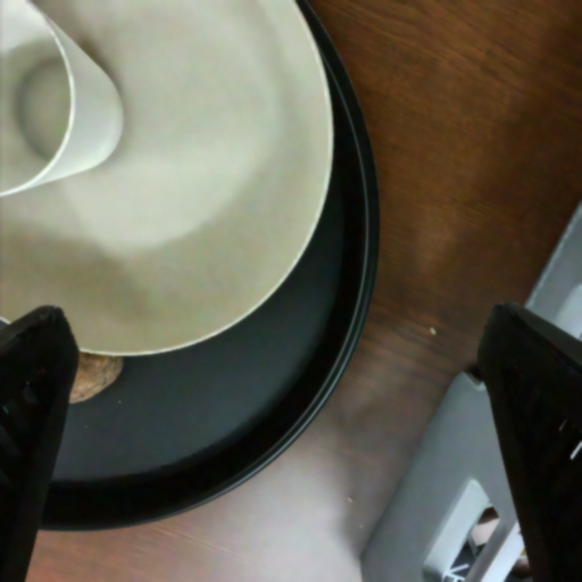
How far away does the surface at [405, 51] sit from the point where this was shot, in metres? 0.255 metres.
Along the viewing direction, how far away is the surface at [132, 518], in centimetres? 29.6 centimetres.
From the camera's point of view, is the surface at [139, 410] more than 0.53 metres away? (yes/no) No.
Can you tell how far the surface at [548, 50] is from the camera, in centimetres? 25.5 centimetres.
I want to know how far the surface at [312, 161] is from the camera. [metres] 0.236 metres.
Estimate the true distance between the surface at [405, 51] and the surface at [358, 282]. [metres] 0.124 metres.
